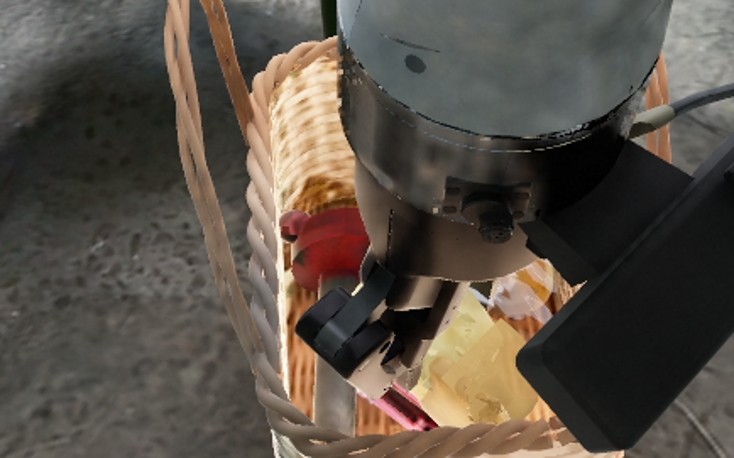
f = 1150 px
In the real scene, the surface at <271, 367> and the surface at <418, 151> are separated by 6.2 in, point to point.
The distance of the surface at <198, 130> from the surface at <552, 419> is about 6.4 in.
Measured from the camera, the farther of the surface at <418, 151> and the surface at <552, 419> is the surface at <552, 419>.
